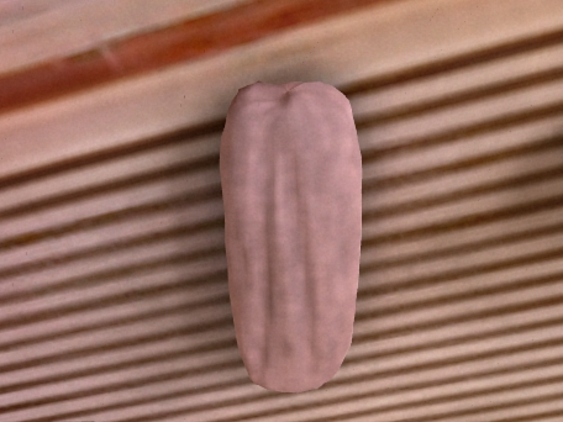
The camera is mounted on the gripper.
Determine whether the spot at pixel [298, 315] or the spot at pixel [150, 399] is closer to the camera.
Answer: the spot at pixel [298, 315]
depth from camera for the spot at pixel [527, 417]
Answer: 19.5 centimeters
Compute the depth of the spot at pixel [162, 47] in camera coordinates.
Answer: 13.1 centimeters
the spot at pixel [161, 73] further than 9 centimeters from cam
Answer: yes
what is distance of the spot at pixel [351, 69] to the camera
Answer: 13.1 centimeters
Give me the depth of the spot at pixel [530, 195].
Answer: 14.7 centimeters
